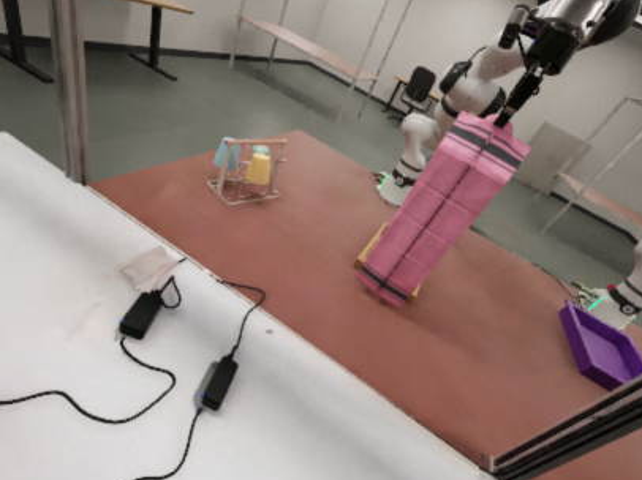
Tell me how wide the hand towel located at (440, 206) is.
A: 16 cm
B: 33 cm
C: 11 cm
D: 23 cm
A
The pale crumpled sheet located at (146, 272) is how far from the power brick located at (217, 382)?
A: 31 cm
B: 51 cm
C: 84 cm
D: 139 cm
A
